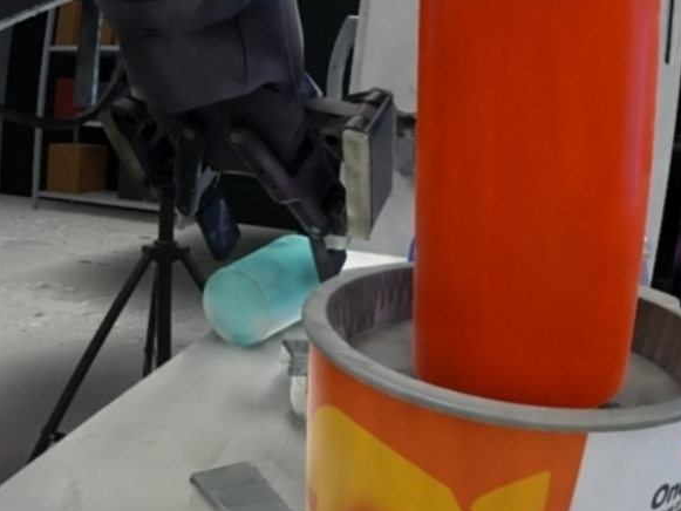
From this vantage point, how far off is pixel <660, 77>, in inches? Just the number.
19.1
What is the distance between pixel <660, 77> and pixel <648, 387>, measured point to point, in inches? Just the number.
19.4
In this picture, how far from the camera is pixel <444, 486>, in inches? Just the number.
2.6
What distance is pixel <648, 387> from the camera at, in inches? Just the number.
3.5
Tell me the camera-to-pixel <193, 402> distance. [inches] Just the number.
9.1
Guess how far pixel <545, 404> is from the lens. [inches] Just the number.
3.0
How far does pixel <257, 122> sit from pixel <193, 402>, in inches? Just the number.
4.5
